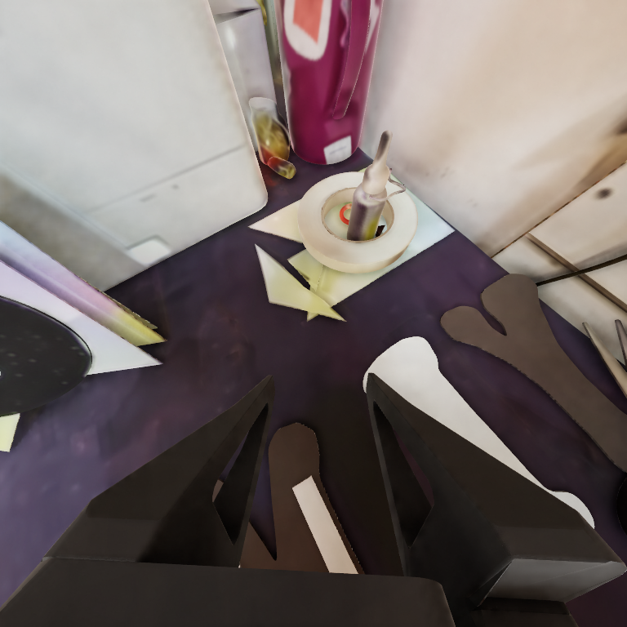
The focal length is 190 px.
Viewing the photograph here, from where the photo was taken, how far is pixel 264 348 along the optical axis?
0.642ft

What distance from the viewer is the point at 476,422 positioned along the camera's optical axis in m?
0.165

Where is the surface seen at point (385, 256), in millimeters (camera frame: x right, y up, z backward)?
(77, 60, -200)

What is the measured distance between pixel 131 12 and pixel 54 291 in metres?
0.180

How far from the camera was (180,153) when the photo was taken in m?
0.164

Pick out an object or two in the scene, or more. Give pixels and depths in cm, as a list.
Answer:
- glue bottle [359, 228]: 19.6 cm
- purple bottle [317, 52]: 18.3 cm
- pastel paper [308, 270]: 21.8 cm
- white tape roll [326, 251]: 20.5 cm

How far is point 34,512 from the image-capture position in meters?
0.159

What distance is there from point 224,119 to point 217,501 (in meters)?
0.260

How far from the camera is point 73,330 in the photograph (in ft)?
0.481

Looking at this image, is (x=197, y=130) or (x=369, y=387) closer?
(x=369, y=387)

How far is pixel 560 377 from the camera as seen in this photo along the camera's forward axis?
0.569ft

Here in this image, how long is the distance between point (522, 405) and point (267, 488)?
9.28 inches

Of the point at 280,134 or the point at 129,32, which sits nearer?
the point at 129,32

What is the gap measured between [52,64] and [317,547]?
0.352 meters

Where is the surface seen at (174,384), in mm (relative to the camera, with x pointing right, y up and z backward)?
(-139, -70, -188)

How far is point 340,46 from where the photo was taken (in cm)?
17.9

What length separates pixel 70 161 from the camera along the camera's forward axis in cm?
13.6

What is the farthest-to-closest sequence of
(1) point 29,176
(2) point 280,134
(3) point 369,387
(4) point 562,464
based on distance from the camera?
(2) point 280,134 → (4) point 562,464 → (1) point 29,176 → (3) point 369,387
